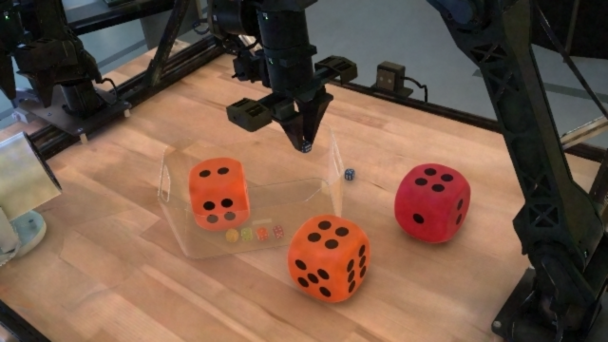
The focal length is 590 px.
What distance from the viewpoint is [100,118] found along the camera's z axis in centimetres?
112.5

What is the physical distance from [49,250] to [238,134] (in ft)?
1.246

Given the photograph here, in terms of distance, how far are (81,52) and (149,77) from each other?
0.176 meters

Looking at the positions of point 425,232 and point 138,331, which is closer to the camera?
point 138,331

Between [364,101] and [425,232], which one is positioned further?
[364,101]

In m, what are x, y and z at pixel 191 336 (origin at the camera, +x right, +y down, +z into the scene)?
(-0.140, 0.206, 0.727)

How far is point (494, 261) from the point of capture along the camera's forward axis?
778 mm

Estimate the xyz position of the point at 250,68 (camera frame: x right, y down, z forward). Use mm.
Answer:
(-69, -132, 756)

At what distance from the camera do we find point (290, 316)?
737 millimetres

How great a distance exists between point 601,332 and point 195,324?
0.476 meters

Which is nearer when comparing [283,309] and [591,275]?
[591,275]

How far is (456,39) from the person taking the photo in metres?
0.532

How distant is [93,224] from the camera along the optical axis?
3.005ft

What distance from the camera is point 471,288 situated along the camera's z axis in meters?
0.746

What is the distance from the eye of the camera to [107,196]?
0.971 meters

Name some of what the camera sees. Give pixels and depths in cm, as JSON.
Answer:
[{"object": "big red die", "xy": [440, 195], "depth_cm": 77.0}, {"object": "big orange die", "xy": [320, 249], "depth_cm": 71.2}]

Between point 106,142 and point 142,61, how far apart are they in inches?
13.25

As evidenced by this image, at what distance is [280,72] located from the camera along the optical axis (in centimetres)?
71.4
